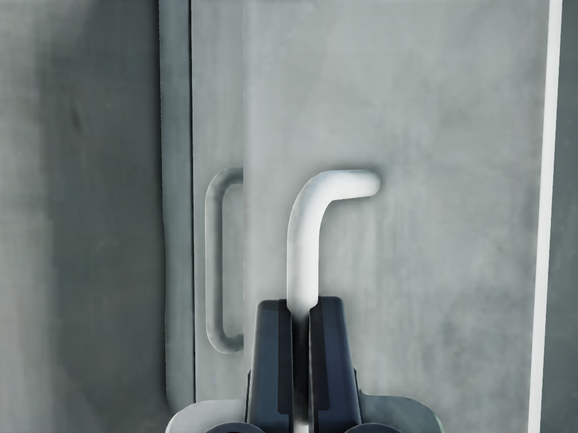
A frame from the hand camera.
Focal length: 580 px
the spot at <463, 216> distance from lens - 0.123 meters
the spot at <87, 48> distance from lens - 0.227 meters
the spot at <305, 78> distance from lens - 0.143 meters
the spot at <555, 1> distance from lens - 0.113 meters
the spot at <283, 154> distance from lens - 0.148 meters
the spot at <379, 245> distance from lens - 0.135 meters
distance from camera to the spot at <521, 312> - 0.118 meters
